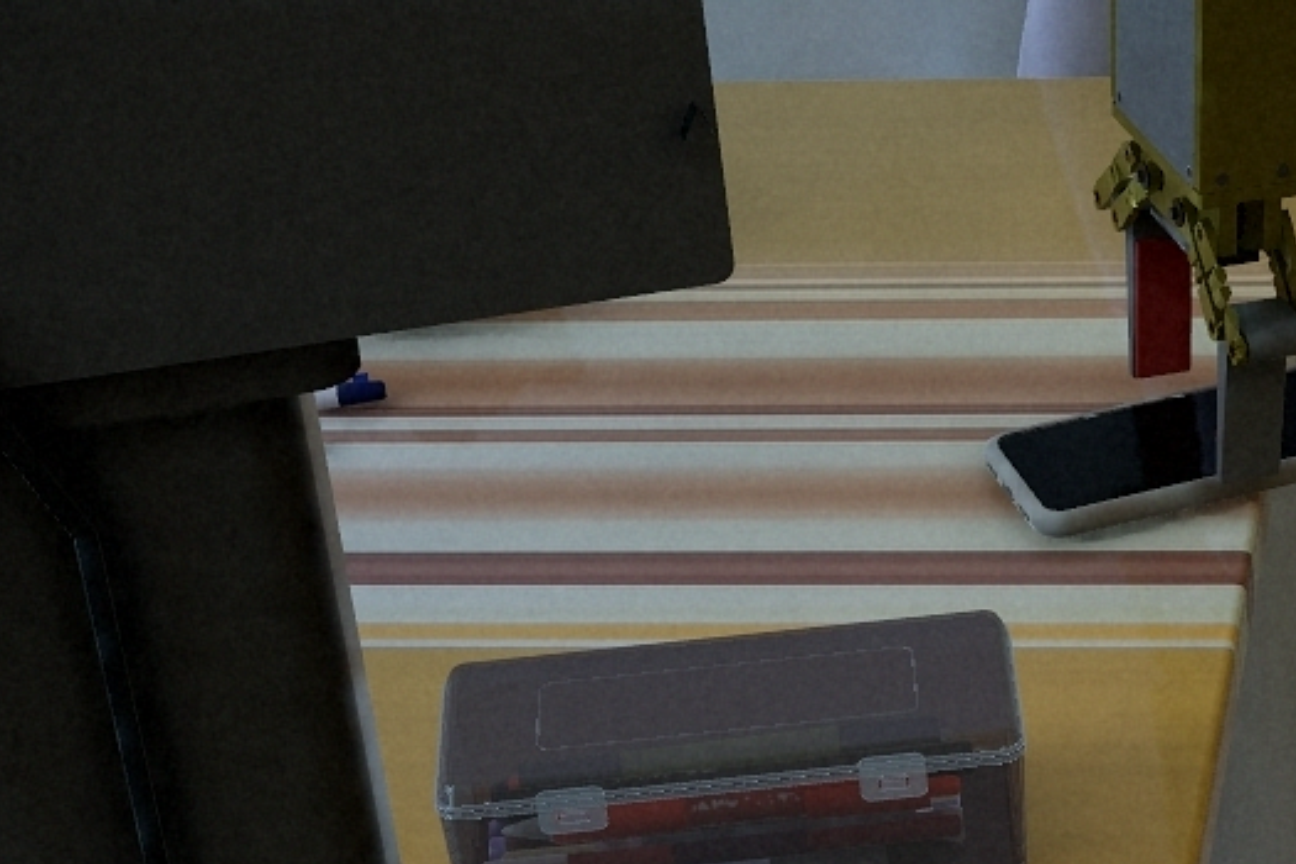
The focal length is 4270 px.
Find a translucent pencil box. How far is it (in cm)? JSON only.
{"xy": [655, 830], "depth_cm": 133.6}
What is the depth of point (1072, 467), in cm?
157.2
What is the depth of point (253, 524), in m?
0.841
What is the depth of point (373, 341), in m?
1.710
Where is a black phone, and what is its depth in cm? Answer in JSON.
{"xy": [1089, 487], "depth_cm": 155.8}
